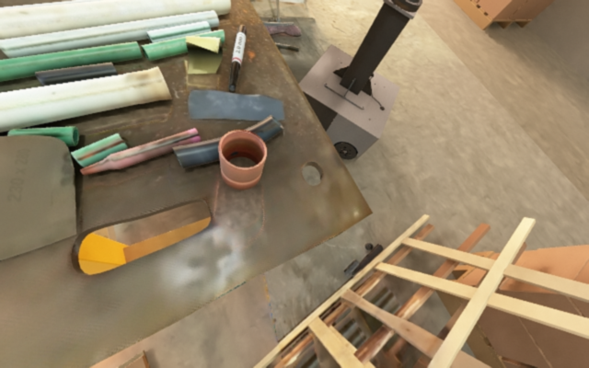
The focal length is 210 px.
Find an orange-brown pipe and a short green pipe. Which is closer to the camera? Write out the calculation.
Orange-brown pipe: at (230, 141), depth ≈ 23.0 cm
Short green pipe: at (167, 51), depth ≈ 29.4 cm
Compare the depths: 23.0 < 29.4
Closer: orange-brown pipe
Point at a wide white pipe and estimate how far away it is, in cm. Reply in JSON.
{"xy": [17, 102], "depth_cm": 19.9}
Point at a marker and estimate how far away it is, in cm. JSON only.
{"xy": [242, 32], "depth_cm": 34.7}
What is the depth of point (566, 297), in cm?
67.5
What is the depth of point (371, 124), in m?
1.08
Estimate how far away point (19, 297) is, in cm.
17.1
